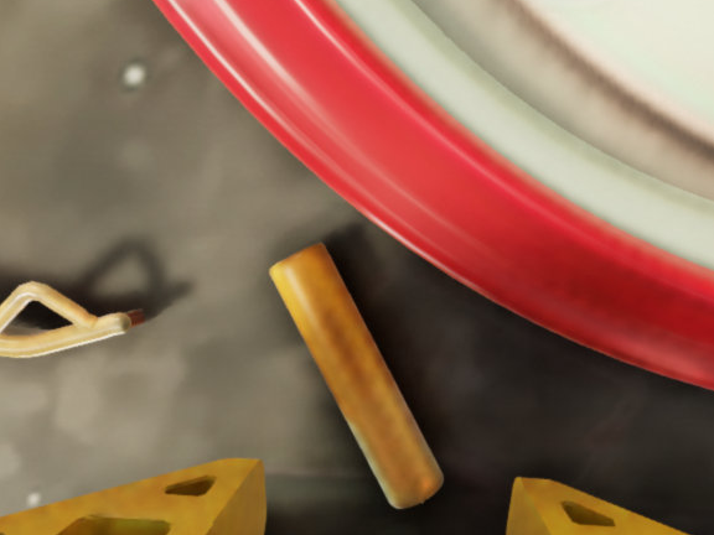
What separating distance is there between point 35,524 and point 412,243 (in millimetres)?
53

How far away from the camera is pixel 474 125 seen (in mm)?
74

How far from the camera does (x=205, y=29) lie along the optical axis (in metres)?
0.072

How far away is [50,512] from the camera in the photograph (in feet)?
0.234

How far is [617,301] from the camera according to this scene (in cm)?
8.0

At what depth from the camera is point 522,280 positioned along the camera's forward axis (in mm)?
80

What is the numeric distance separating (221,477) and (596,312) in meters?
0.054

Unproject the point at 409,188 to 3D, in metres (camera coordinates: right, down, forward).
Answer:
(0.006, -0.010, 0.077)

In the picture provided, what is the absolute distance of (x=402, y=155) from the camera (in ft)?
0.243

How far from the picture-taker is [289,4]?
2.65 inches

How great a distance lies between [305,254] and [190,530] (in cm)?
4.6

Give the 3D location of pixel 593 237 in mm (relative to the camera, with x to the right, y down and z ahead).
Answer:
(28, -4, 73)

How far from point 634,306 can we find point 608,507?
25 mm

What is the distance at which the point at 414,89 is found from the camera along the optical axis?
0.232 ft

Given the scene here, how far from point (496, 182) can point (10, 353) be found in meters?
0.082

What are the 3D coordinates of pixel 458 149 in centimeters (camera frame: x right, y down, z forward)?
(1.1, -1.3, 7.0)

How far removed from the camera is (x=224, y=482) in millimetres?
81
